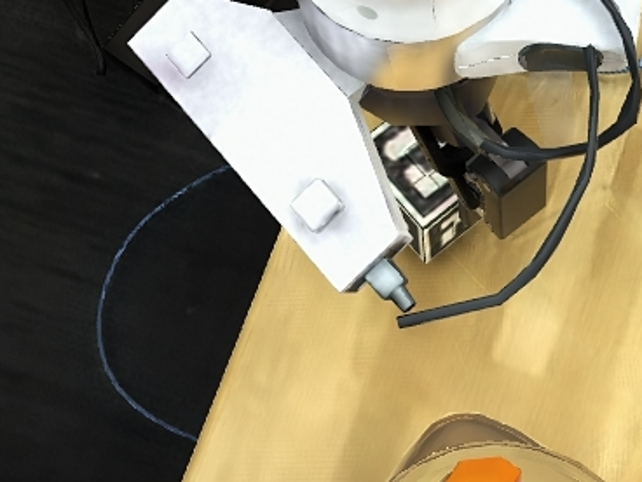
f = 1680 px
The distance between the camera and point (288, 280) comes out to 844 millimetres.
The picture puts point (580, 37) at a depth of 608 millimetres.
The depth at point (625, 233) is 838 millimetres.
